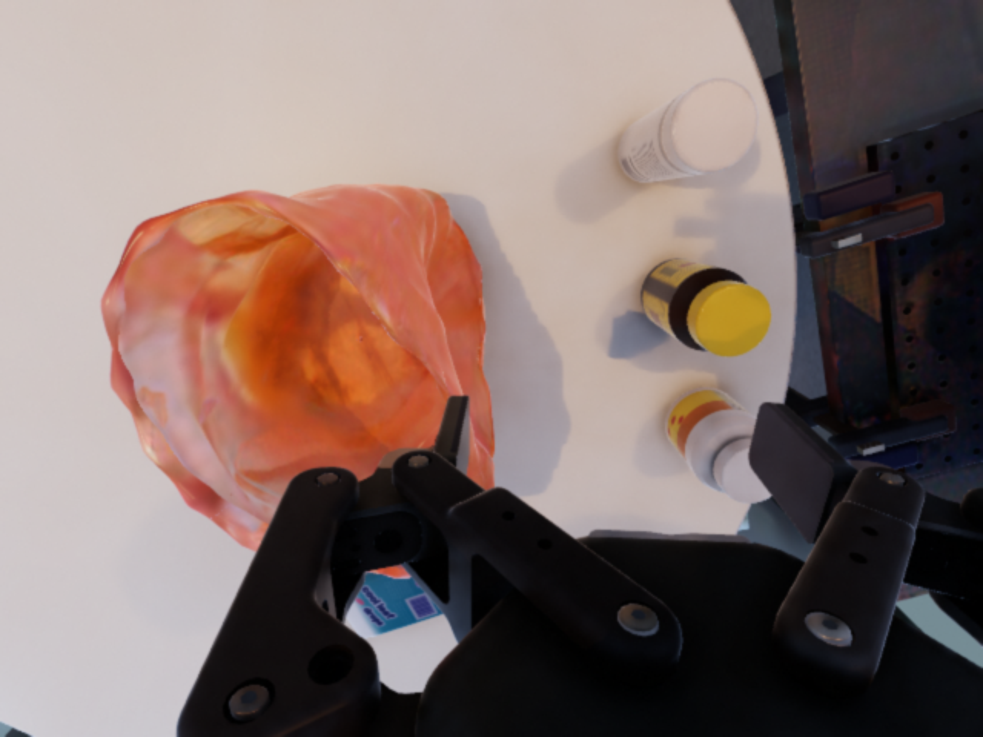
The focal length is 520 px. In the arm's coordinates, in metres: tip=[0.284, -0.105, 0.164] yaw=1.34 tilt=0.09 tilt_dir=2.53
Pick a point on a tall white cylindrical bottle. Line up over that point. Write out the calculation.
Tall white cylindrical bottle: at (642, 143)
Spot straight below the gripper: (542, 294)
Error right in the picture ≈ 0.047 m
Error up in the picture ≈ 0.098 m
Picture right, in the arm's axes = (cos(yaw), sin(yaw)) = (cos(1.34), sin(1.34)) = (0.229, 0.973)
Picture up, in the arm's axes = (-sin(yaw), cos(yaw)) = (-0.973, 0.229)
Move = error right * picture right + error up * picture up = 0.047 * (0.229, 0.973) + 0.098 * (-0.973, 0.229) = (-0.085, 0.068) m
Target = tip + move = (0.284, -0.105) + (-0.085, 0.068) = (0.199, -0.037) m
Distance to move = sqrt((-0.085)^2 + 0.068^2) = 0.109 m
Lined up before moving (within 0.02 m)? 0.109 >= 0.02, so no
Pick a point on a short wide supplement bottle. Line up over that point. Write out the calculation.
Short wide supplement bottle: at (688, 430)
Spot straight below the gripper: (542, 294)
Error right in the picture ≈ 0.105 m
Error up in the picture ≈ -0.087 m
Picture right, in the arm's axes = (cos(yaw), sin(yaw)) = (cos(1.34), sin(1.34)) = (0.229, 0.973)
Picture up, in the arm's axes = (-sin(yaw), cos(yaw)) = (-0.973, 0.229)
Move = error right * picture right + error up * picture up = 0.105 * (0.229, 0.973) + (-0.087) * (-0.973, 0.229) = (0.109, 0.082) m
Target = tip + move = (0.284, -0.105) + (0.109, 0.082) = (0.393, -0.023) m
Distance to move = sqrt(0.109^2 + 0.082^2) = 0.136 m
Lined up before moving (within 0.02 m)? 0.136 >= 0.02, so no
